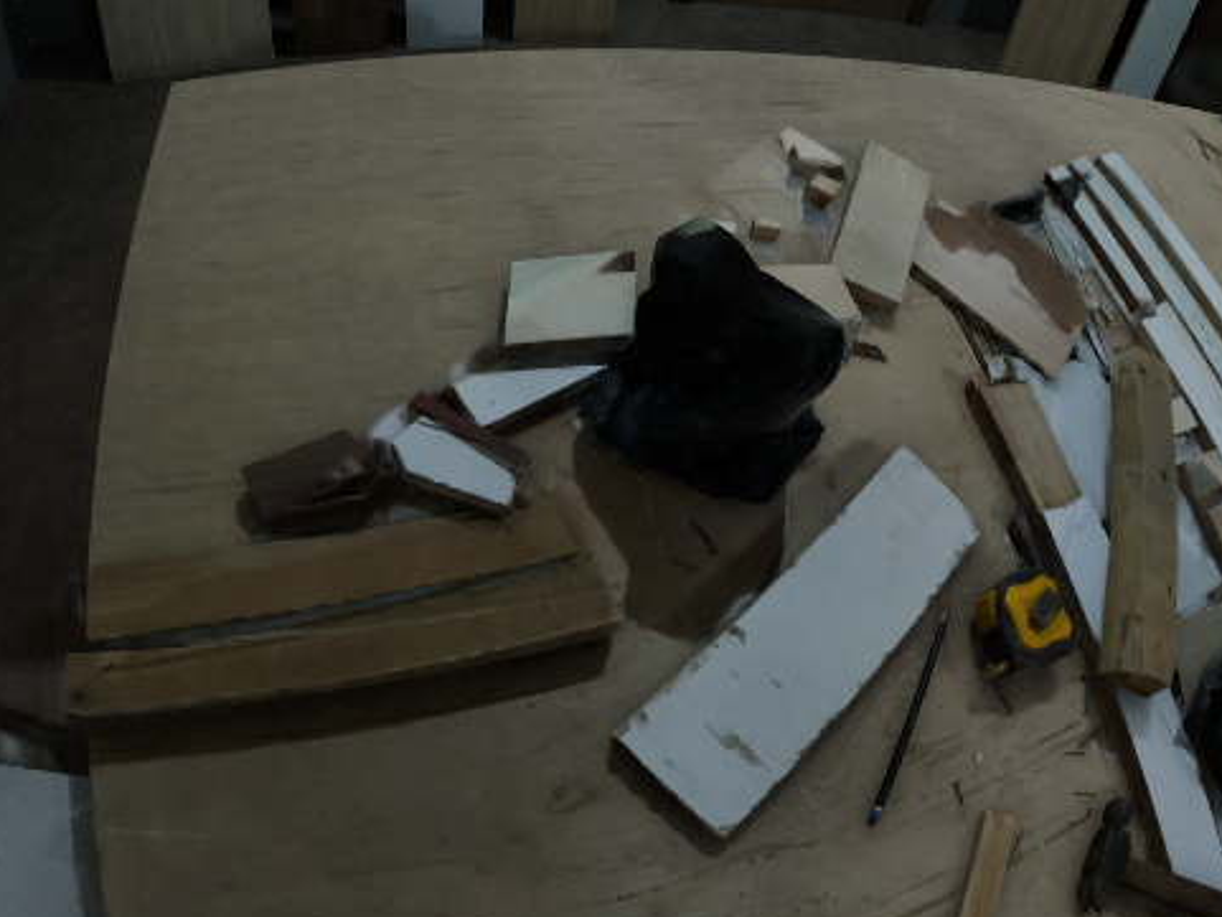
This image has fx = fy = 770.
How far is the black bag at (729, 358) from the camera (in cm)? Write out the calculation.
True size ≈ 16.5 cm
Edge pixels: (673, 479), (769, 274)
Size in pixels = √((769 − 673)² + (479 − 274)²) = 226 px
Distance = focal length × true size ÷ size in pixels = 770 × 16.5 ÷ 226 = 56.2 cm
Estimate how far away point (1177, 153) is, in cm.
103.9
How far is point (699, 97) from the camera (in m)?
0.855
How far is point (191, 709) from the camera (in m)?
0.417
